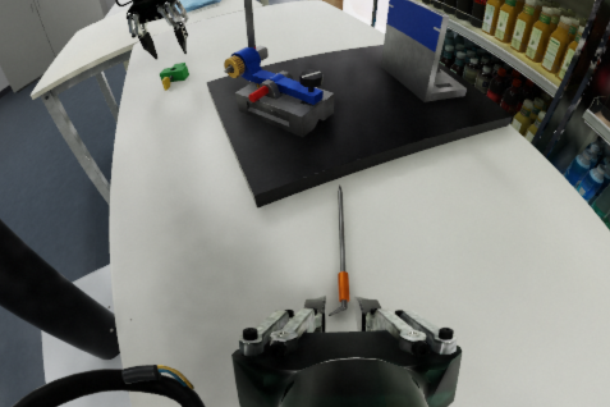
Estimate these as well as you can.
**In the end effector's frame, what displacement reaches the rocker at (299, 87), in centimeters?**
You'd move 4.3 centimetres to the left, 20.8 centimetres up and 12.5 centimetres forward.

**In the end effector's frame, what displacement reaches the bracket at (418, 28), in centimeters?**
You'd move 11.0 centimetres to the right, 31.1 centimetres up and 14.4 centimetres forward.

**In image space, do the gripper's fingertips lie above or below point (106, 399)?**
In the image, the gripper's fingertips are above point (106, 399).

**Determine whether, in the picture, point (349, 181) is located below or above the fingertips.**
In the picture, point (349, 181) is above the fingertips.

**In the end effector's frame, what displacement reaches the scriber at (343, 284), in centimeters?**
You'd move 0.4 centimetres to the right, 0.3 centimetres up and 3.3 centimetres forward.

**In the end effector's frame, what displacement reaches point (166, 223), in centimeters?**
You'd move 18.5 centimetres to the left, 5.4 centimetres up and 8.4 centimetres forward.

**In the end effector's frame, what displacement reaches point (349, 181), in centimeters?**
You'd move 1.4 centimetres to the right, 9.6 centimetres up and 12.3 centimetres forward.

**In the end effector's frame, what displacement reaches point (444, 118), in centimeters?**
You'd move 14.7 centimetres to the right, 19.1 centimetres up and 17.4 centimetres forward.

